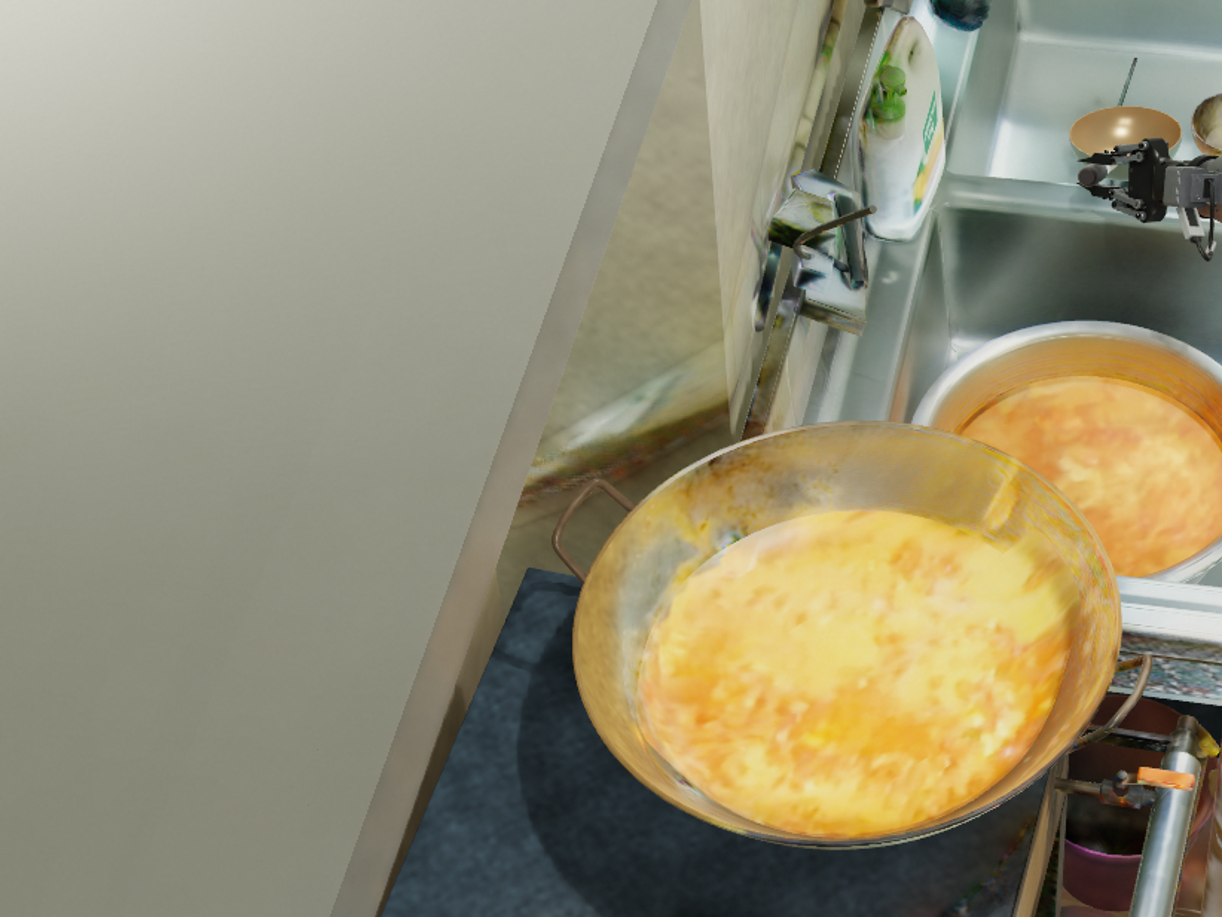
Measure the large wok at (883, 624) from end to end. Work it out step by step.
Real span ≈ 50.4 cm
Edges: (584, 704), (1111, 564)
Apparent span = √((1111 - 584)² + (704 - 564)²) = 545 px
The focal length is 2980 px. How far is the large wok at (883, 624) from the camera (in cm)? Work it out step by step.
Distance = focal length · real span / apparent span = 2980 · 50.4 / 545 = 275.6 cm
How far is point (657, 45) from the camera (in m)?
1.922
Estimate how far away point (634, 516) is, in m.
2.843
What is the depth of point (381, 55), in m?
1.662
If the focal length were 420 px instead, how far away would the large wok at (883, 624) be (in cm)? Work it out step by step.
Distance = focal length · real span / apparent span = 420 · 50.4 / 545 = 38.8 cm
